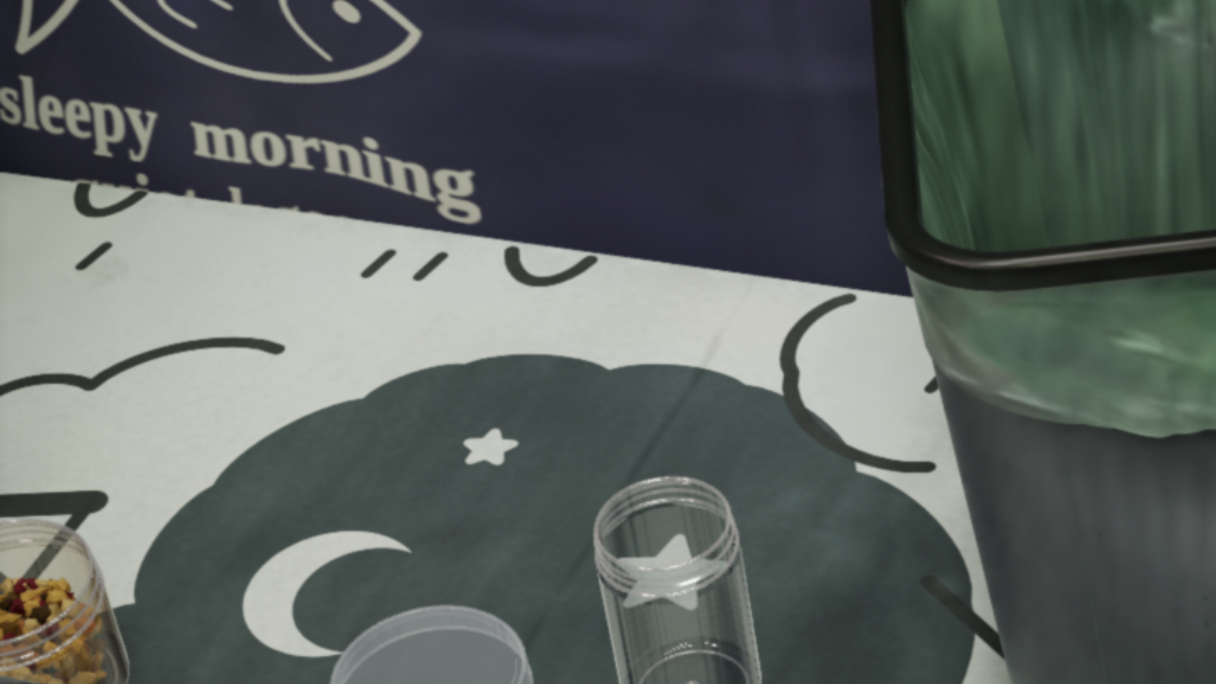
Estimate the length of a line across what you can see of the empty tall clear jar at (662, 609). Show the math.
Real size ≈ 5.8 cm
Endpoints: (607, 621), (747, 593)
Size in pixels = √((747 - 607)² + (621 - 593)²) = 143 px
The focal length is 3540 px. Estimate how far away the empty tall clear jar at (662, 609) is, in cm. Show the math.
Distance from the camera = focal length · real size / size in pixels = 3540 · 5.8 / 143 = 143.6 cm
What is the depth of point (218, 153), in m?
1.773
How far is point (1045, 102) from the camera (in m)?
1.438
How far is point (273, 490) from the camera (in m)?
1.616
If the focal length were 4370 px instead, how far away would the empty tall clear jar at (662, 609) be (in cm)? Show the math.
Distance from the camera = focal length · real size / size in pixels = 4370 · 5.8 / 143 = 177.2 cm
